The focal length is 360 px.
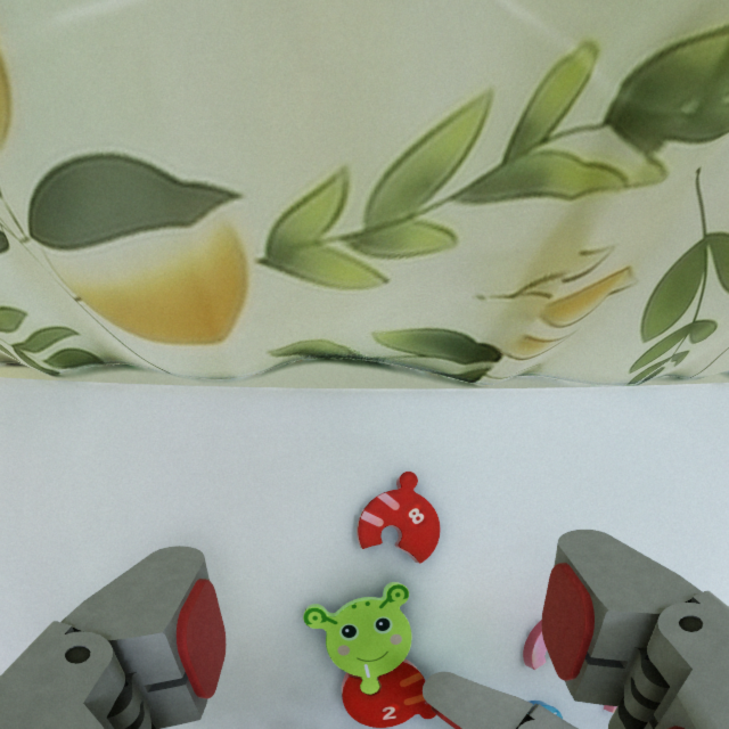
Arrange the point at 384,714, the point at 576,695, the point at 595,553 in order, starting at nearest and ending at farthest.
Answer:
1. the point at 576,695
2. the point at 595,553
3. the point at 384,714

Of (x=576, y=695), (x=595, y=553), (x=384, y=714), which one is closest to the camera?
(x=576, y=695)

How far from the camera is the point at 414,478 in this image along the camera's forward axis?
0.216 metres

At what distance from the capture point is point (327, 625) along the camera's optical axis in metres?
0.168

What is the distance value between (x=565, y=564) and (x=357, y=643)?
146 millimetres

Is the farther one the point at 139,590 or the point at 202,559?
the point at 202,559

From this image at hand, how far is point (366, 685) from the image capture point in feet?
0.494

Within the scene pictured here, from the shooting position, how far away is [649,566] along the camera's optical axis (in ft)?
0.209

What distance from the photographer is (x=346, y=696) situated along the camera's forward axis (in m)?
0.146

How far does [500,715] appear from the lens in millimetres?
95

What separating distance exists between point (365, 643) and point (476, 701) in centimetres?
7.8

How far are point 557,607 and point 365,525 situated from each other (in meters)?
0.138

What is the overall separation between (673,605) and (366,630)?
0.172 meters

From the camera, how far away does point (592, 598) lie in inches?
2.41

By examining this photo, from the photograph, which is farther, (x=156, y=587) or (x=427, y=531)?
(x=427, y=531)

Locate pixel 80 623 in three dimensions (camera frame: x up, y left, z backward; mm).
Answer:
(-58, 64, -48)

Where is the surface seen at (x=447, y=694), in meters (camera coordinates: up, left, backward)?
(-0.150, -0.038, -0.113)

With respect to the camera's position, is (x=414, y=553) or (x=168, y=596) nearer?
(x=168, y=596)

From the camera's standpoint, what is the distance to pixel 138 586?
0.069 m

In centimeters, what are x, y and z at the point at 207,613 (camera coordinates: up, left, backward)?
(-6.8, 4.3, -7.6)

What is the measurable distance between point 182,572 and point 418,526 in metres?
0.153

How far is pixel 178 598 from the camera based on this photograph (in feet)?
0.222

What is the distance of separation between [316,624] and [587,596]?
6.35 inches
